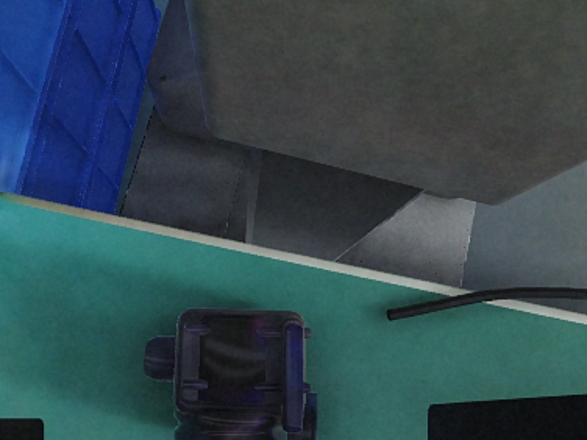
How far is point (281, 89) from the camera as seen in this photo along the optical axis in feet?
0.657

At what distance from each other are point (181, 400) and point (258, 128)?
14.0 centimetres

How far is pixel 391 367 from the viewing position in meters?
0.187

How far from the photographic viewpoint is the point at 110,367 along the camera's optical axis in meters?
0.176

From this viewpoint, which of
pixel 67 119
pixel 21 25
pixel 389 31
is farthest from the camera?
pixel 67 119

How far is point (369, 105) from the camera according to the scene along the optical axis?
7.78 inches

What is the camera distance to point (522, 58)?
0.504 ft

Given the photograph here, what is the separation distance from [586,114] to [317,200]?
0.754 ft

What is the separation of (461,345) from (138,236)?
129mm

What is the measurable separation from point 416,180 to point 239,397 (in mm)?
159

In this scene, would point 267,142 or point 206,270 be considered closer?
point 206,270

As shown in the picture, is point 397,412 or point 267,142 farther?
point 267,142

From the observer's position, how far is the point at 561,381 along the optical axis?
0.633ft

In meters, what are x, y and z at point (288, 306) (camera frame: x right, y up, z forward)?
(-0.003, -0.033, 0.188)

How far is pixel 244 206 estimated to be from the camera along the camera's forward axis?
0.725 m

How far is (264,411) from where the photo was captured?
0.144 meters

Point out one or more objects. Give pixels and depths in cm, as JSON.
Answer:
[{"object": "blue crate", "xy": [46, 156], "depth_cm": 53.8}]

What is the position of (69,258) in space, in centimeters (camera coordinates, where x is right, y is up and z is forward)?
(-8.6, -1.5, 18.3)
